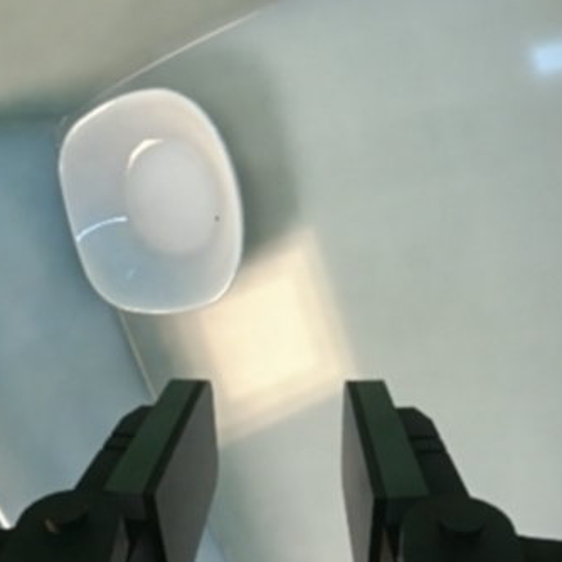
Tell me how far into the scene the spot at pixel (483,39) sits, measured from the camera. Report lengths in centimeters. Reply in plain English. Looking through the camera, the spot at pixel (483,39) is about 21.4 cm away.
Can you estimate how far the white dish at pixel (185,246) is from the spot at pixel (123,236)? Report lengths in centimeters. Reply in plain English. Measured point to point, the spot at pixel (123,236) and the white dish at pixel (185,246) are 4.6 cm apart.
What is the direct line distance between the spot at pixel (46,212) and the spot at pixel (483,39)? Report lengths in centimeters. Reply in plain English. Going straight from the spot at pixel (46,212) to the spot at pixel (483,39) covers 28.1 cm.
